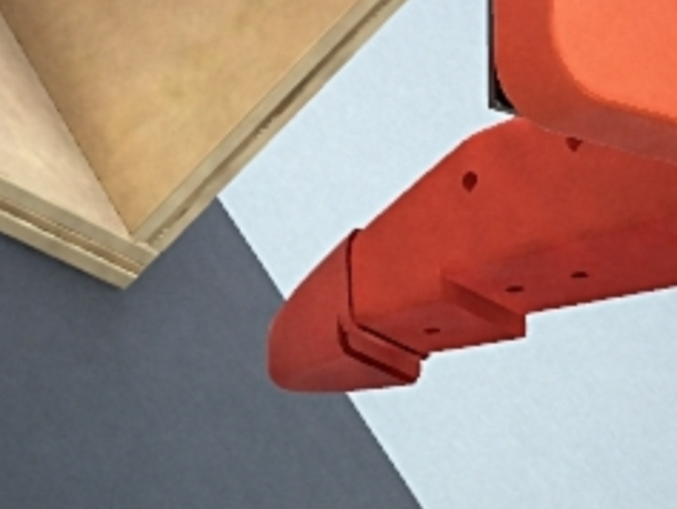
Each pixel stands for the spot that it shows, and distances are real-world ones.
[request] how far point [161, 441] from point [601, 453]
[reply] 16.1 cm
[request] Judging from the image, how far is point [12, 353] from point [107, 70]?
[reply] 5.0 cm
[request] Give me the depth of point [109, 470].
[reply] 35.8 cm
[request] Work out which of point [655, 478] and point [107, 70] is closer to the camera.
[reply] Point [107, 70]
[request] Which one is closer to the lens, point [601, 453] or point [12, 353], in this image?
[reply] Point [12, 353]
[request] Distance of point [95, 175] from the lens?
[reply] 39.7 cm
